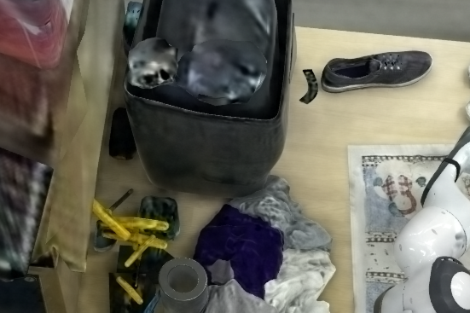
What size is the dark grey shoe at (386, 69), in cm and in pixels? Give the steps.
True span ≈ 23.5 cm
Edges: (321, 75), (432, 66)
Span in pixels = √((432 − 321)² + (75 − 66)²) = 111 px
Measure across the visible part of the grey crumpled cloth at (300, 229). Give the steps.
True span ≈ 18.4 cm
Edges: (256, 191), (325, 251)
Span in pixels = √((325 − 256)² + (251 − 191)²) = 91 px
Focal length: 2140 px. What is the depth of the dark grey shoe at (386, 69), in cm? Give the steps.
Depth = focal length × true span ÷ span in pixels = 2140 × 23.5 ÷ 111 = 453.1 cm
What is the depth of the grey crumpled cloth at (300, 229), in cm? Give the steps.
Depth = focal length × true span ÷ span in pixels = 2140 × 18.4 ÷ 91 = 432.7 cm
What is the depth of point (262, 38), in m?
4.20
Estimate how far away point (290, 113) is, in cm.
445.4
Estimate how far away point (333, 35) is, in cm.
455.5
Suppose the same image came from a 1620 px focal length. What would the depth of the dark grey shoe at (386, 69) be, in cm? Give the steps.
Depth = focal length × true span ÷ span in pixels = 1620 × 23.5 ÷ 111 = 343.0 cm
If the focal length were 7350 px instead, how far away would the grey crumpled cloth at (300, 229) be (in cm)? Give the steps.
Depth = focal length × true span ÷ span in pixels = 7350 × 18.4 ÷ 91 = 1486.2 cm
